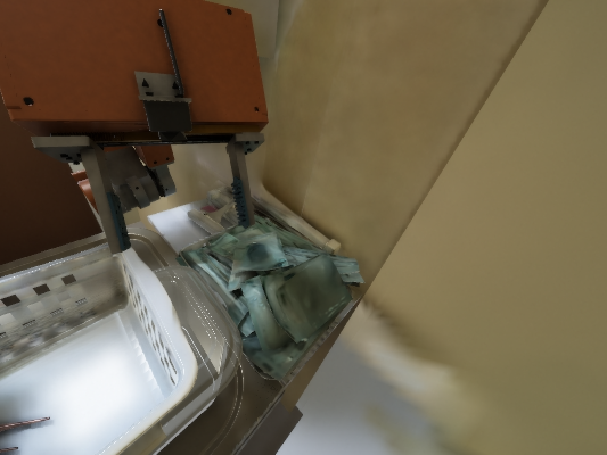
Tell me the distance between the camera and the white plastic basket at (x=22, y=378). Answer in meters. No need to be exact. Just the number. 0.16
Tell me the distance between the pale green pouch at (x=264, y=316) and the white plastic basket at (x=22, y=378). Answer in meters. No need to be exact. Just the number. 0.25
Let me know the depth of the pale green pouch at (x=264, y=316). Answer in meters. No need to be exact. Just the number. 0.32
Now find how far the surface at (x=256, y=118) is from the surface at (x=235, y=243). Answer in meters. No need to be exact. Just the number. 0.30
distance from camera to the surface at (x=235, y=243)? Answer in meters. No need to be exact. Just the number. 0.42
